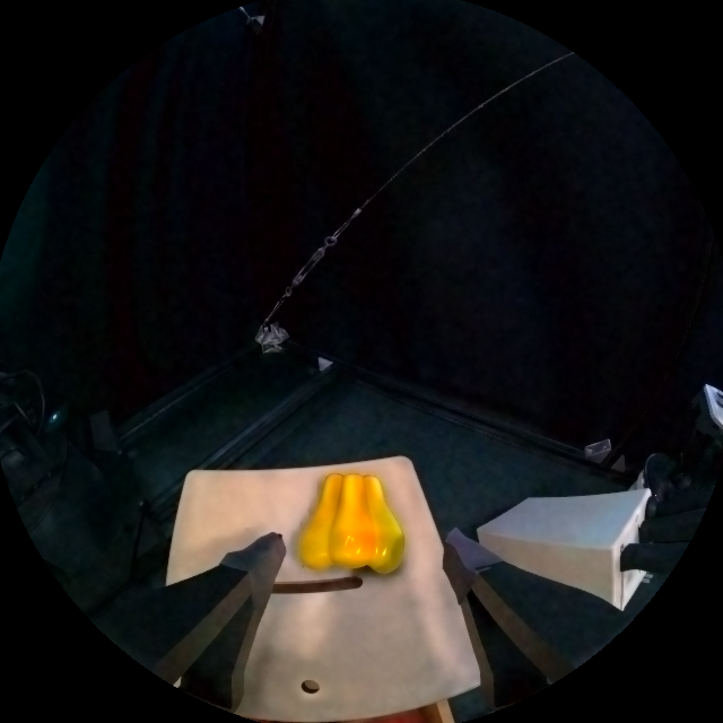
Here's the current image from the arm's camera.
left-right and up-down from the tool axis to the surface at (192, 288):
248 mm to the left, 125 mm up.
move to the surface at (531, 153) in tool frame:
161 mm to the right, 248 mm up, 121 mm forward.
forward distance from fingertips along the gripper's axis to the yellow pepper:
11 mm.
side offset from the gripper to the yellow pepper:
3 mm to the left.
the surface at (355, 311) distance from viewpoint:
360 mm.
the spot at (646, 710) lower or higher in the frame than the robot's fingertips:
Lower.
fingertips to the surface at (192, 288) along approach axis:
262 mm.
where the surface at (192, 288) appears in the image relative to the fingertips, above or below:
Above.
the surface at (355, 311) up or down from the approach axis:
Up.
